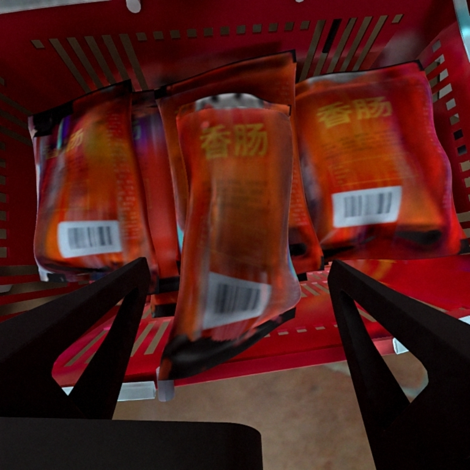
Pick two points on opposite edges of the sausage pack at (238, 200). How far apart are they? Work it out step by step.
True size ≈ 14.9 cm
Endpoints: (228, 360), (246, 93)
Size in pixels = √((246 − 228)² + (360 − 93)²) = 268 px
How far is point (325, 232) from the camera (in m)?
0.163
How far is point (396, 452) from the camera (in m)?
0.072
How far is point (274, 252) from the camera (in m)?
0.126
